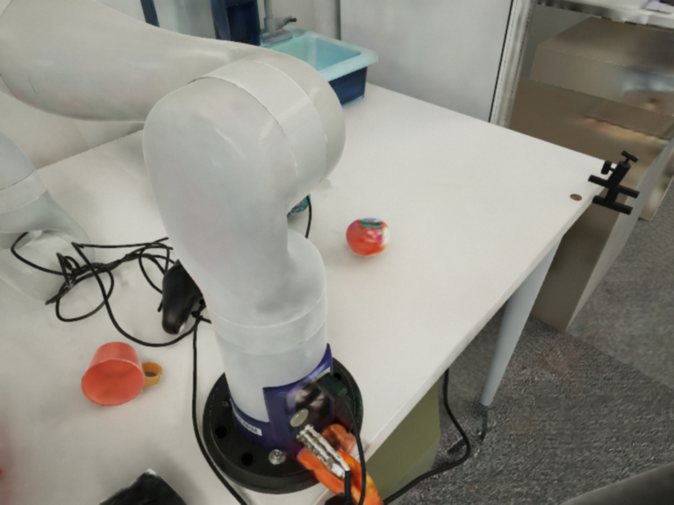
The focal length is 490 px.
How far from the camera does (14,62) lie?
1.084 feet

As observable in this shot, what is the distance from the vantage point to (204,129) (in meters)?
0.24

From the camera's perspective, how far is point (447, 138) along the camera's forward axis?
957 millimetres

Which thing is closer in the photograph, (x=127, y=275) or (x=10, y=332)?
(x=10, y=332)

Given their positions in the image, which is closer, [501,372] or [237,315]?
[237,315]

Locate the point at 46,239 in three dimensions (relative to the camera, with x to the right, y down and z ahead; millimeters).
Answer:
(-361, -16, 607)

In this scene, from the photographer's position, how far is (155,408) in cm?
50.4

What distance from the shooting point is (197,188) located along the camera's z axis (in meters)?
0.26

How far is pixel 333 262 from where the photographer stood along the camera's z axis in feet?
2.23

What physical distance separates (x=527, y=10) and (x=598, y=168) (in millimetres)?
320

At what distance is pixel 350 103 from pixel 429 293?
23.47 inches

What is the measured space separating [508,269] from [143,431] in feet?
1.61

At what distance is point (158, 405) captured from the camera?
50.7 cm

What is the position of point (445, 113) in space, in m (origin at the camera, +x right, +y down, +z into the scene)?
(0.232, -0.298, 1.045)

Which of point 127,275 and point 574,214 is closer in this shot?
point 127,275

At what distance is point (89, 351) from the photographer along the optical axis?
0.56 metres

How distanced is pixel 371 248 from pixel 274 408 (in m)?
0.31
